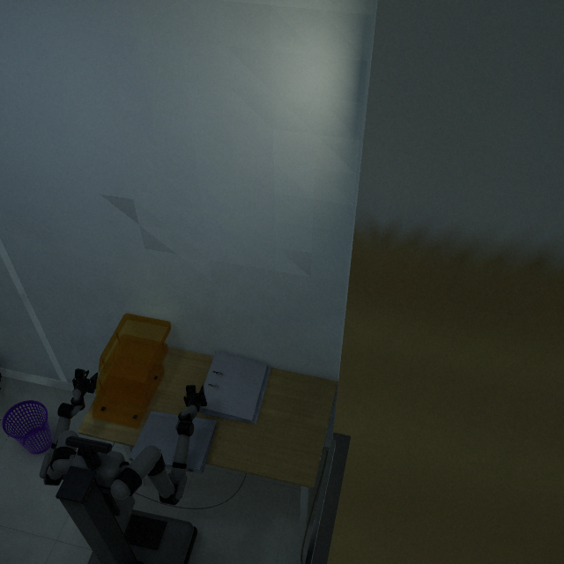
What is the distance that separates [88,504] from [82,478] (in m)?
0.101

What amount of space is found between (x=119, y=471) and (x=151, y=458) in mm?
131

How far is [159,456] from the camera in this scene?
2.518 meters

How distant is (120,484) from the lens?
7.817 feet

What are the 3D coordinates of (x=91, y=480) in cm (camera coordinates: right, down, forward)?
(-72.1, 75.1, 231.2)

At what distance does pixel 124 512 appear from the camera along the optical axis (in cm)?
264.8

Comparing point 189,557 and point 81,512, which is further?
point 189,557

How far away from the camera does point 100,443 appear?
2.343 m

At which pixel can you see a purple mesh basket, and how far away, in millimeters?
(29, 432), 3796 millimeters

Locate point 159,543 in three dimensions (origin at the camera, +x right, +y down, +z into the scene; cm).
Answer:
(-63.4, 134.7, 315.4)

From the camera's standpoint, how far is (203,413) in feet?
10.087

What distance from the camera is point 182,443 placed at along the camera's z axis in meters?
2.744

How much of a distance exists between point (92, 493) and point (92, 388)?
65.3cm

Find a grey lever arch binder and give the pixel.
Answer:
(226, 399)

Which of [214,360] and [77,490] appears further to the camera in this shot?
[214,360]

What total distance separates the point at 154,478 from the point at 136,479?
14.3 cm

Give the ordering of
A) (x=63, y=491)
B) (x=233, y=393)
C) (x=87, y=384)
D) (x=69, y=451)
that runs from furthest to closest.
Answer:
(x=233, y=393) → (x=87, y=384) → (x=69, y=451) → (x=63, y=491)

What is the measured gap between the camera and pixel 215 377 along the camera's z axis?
3.152 meters

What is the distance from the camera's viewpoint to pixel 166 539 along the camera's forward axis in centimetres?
317.3
